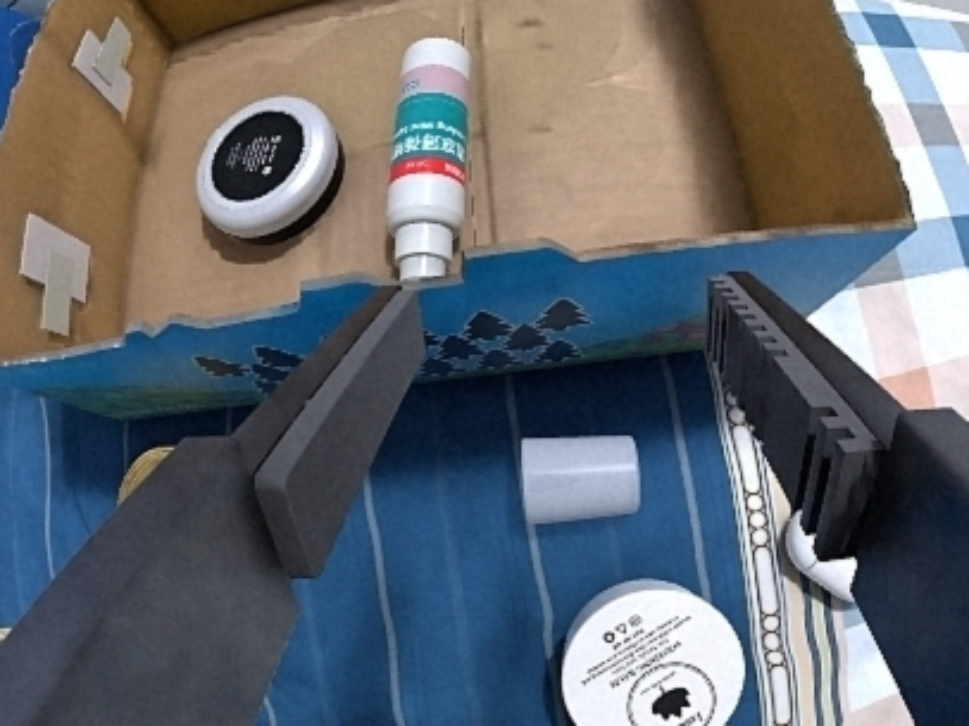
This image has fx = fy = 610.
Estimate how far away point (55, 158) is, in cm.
20.6
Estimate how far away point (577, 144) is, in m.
0.28
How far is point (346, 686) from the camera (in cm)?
23.7
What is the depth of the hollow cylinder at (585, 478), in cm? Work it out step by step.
Actual size ~ 4.3 cm
Endpoints: (524, 481), (640, 477)
Size in the image = sqrt((640 - 524)**2 + (481 - 477)**2) = 116 px
Distance from the camera = focal length * actual size / size in the image = 610 * 4.3 / 116 = 22.6 cm
